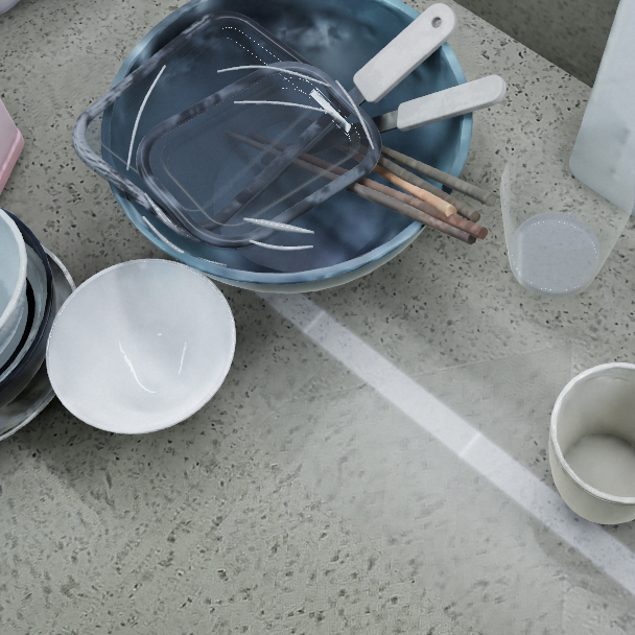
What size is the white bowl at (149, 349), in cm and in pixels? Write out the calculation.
True size ≈ 12.7 cm
Opposite edges: (46, 346), (234, 346)
Size in the image = 234 − 46 = 188 px
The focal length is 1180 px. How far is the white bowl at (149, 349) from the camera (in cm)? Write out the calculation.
Distance from the camera = focal length × true size ÷ size in the image = 1180 × 12.7 ÷ 188 = 79.7 cm
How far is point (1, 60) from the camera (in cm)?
98.4
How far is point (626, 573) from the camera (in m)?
0.77
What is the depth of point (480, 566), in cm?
77.7
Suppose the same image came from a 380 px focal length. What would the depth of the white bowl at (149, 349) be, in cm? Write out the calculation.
Distance from the camera = focal length × true size ÷ size in the image = 380 × 12.7 ÷ 188 = 25.7 cm
